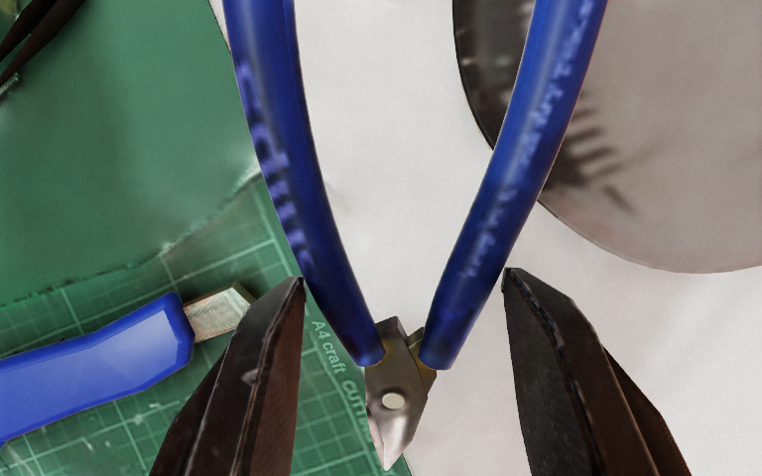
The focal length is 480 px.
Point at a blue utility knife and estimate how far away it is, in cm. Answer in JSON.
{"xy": [77, 385], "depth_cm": 20.2}
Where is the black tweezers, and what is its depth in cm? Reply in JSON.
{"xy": [49, 11], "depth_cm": 19.2}
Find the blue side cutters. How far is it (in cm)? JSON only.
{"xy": [505, 201], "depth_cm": 9.1}
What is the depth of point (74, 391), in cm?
20.3
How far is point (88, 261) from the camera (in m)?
0.214
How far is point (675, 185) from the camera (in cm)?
14.1
